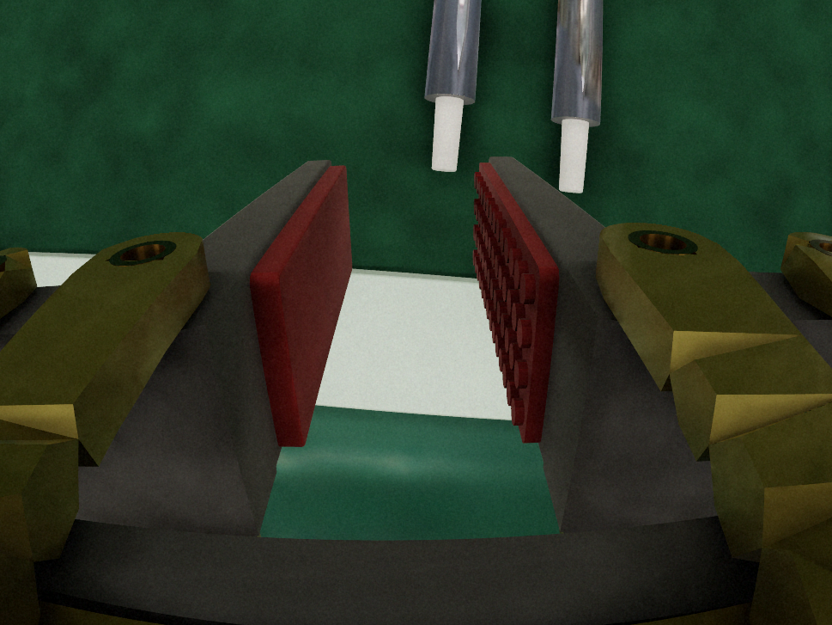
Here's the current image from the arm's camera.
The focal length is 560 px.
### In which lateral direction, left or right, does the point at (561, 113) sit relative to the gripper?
Right

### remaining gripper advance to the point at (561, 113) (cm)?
~7.1 cm

